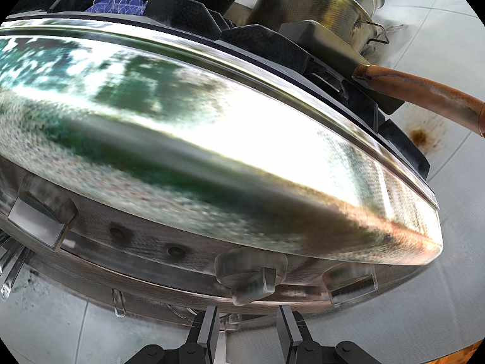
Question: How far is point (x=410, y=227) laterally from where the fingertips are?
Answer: 12.5 cm right

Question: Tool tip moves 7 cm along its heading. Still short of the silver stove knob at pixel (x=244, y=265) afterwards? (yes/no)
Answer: No

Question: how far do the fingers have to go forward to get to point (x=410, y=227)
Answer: About 0.5 cm

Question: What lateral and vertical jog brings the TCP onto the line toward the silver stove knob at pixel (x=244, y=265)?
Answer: 0.3 cm left, 3.0 cm up

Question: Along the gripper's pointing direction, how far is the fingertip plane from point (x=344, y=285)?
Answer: About 6.7 cm

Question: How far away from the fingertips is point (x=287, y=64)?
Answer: About 19.6 cm

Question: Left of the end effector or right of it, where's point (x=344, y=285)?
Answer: Right

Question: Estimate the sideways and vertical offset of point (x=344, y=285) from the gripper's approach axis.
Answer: 10.6 cm right, 2.4 cm down

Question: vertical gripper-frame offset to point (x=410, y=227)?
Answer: 5.6 cm up

